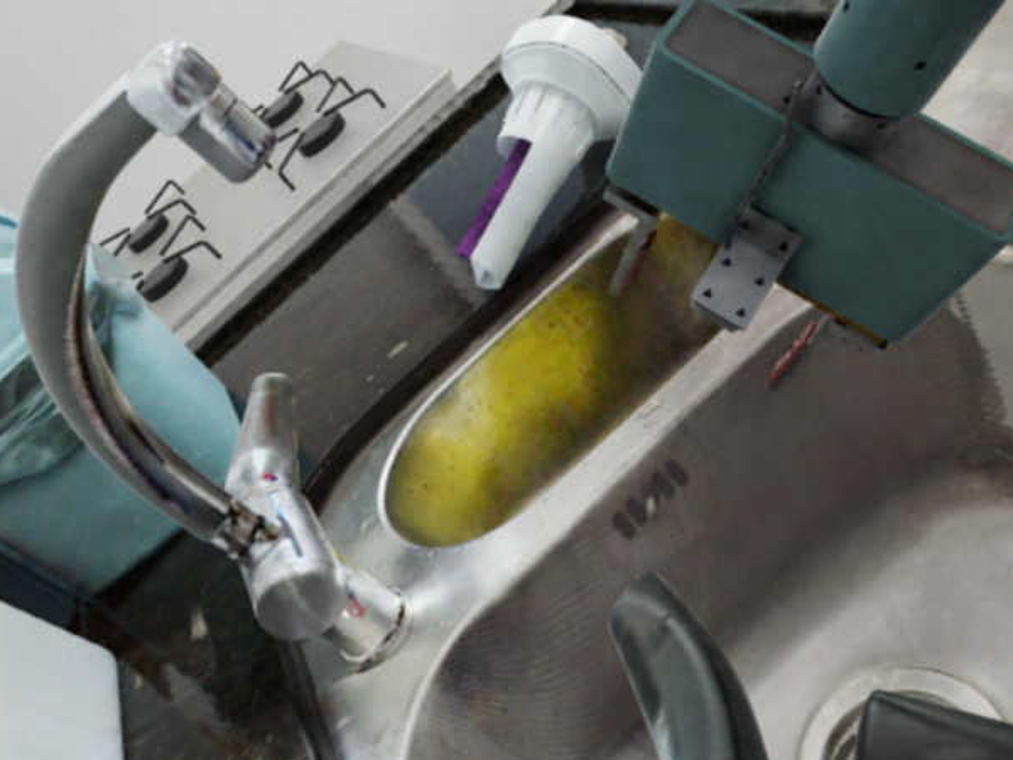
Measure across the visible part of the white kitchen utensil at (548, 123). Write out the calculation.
True size ≈ 20.0 cm
Opposite edges: (486, 288), (588, 22)
Apparent size = sqrt((588 - 486)^2 + (288 - 22)^2) = 285 px
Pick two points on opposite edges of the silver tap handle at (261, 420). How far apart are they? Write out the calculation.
True size ≈ 6.7 cm
Opposite edges: (261, 374), (261, 488)
Apparent size = 488 - 374 = 114 px
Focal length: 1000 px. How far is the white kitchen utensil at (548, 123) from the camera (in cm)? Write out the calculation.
Depth = focal length * true size / apparent size = 1000 * 20.0 / 285 = 70.2 cm
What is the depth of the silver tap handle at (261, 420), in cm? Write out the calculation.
Depth = focal length * true size / apparent size = 1000 * 6.7 / 114 = 58.8 cm
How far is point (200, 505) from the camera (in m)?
0.50
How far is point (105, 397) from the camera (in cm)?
44.9
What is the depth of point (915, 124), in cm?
39.1
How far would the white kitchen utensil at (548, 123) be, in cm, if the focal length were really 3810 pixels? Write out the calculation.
Depth = focal length * true size / apparent size = 3810 * 20.0 / 285 = 267.4 cm
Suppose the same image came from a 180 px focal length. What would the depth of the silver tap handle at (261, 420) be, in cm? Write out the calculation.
Depth = focal length * true size / apparent size = 180 * 6.7 / 114 = 10.6 cm
